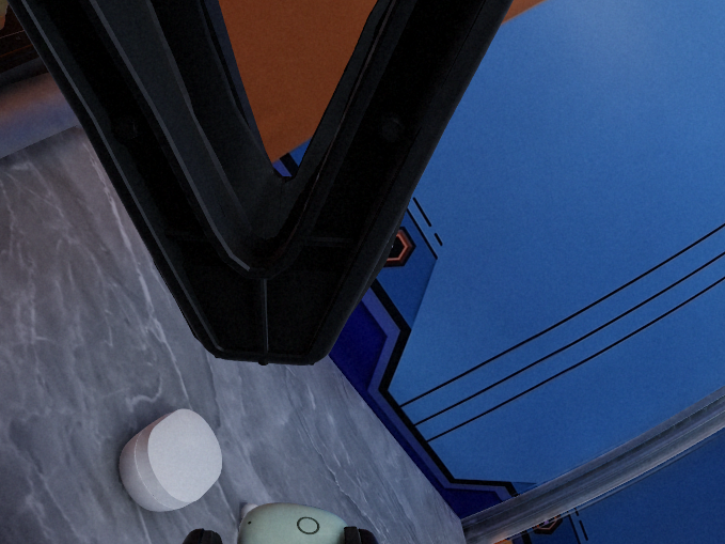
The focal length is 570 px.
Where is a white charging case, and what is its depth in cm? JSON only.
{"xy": [191, 461], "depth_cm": 25.2}
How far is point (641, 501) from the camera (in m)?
0.632
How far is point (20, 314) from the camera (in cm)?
23.8
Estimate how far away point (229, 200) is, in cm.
6.1
